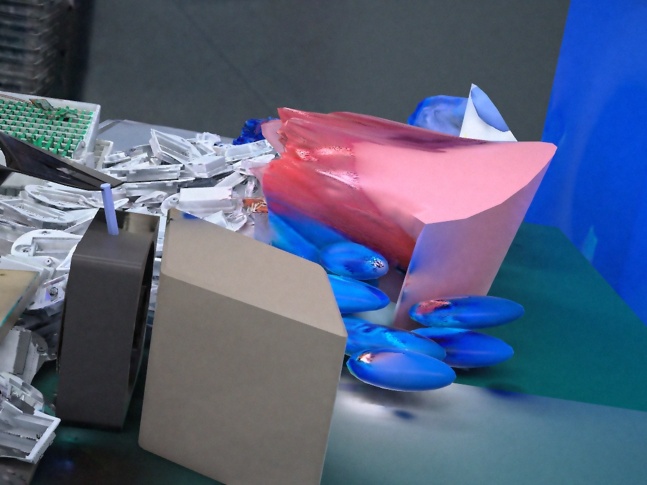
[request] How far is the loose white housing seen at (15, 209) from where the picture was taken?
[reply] From where the picture was taken, the loose white housing seen at (15, 209) is about 106.6 cm away.
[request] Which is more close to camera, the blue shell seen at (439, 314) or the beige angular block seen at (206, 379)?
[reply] In the comparison between the blue shell seen at (439, 314) and the beige angular block seen at (206, 379), the closer to the camera is the beige angular block.
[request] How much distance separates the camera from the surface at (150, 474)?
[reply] The estimated depth of the surface at (150, 474) from the camera is 74.7 cm.
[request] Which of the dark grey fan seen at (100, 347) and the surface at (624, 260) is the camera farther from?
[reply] Checking the dark grey fan seen at (100, 347) against the surface at (624, 260), the farther from the camera turns out to be the surface at (624, 260).
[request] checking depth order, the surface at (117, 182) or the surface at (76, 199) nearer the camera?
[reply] Of the surface at (76, 199) and the surface at (117, 182), the one nearer the lens is the surface at (117, 182).
